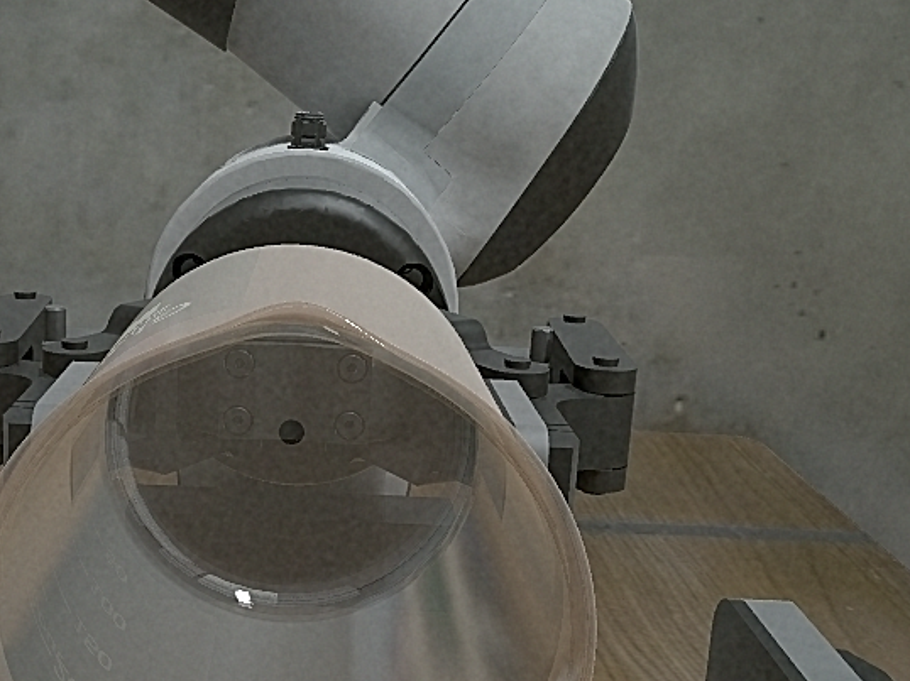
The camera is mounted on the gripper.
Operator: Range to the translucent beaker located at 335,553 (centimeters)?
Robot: Looks like 24.9 cm.
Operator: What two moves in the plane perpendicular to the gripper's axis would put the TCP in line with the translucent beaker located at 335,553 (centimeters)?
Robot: Shift 0.4 cm right and 2.4 cm down.
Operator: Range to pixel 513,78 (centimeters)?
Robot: Looks like 41.1 cm.
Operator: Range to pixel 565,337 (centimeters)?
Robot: Looks like 28.7 cm.
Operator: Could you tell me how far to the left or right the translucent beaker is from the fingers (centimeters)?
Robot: Estimate: 0.4 cm right.
